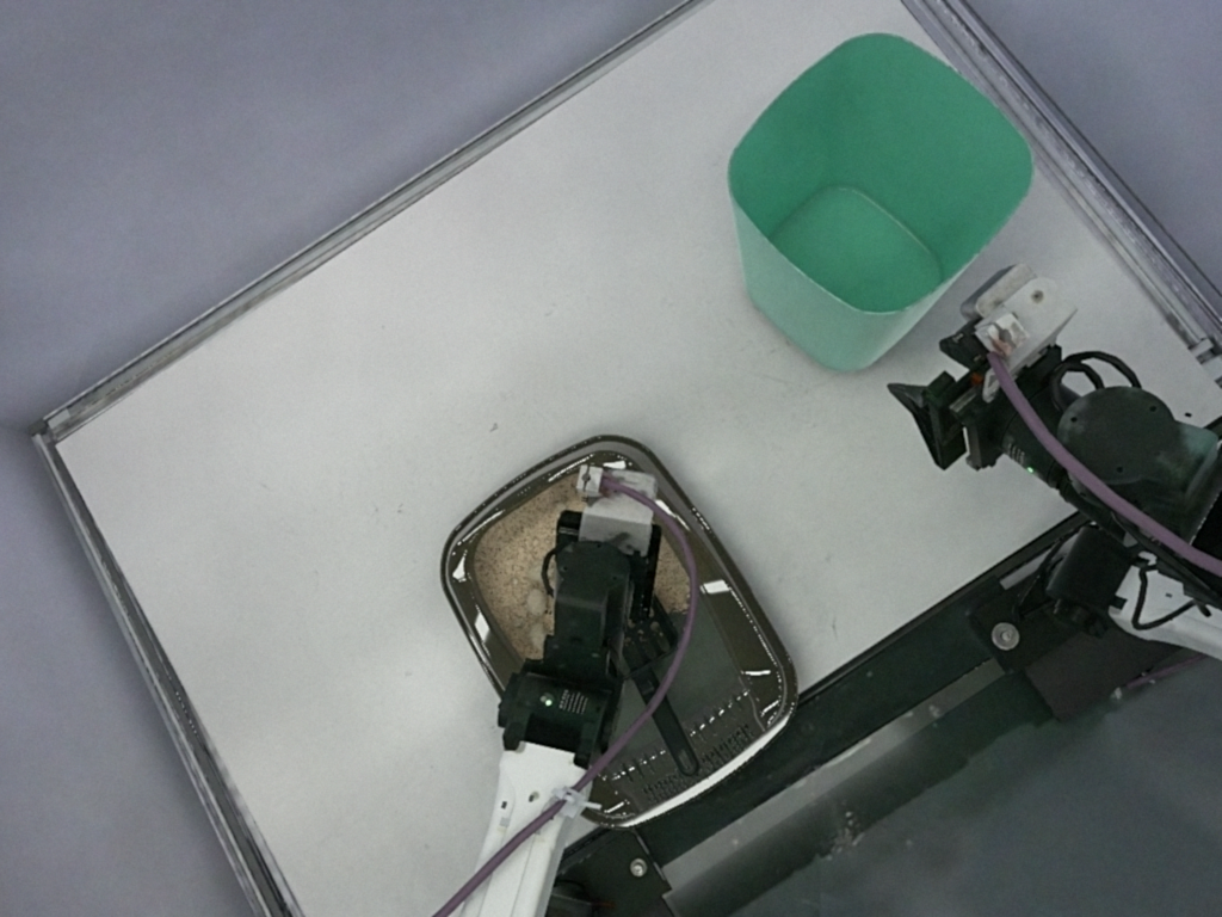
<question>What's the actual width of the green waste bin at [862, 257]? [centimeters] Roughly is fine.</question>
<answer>28</answer>
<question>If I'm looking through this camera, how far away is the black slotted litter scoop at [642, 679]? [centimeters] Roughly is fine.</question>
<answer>93</answer>
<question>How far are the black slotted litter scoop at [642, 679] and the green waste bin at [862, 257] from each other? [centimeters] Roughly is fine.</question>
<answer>51</answer>
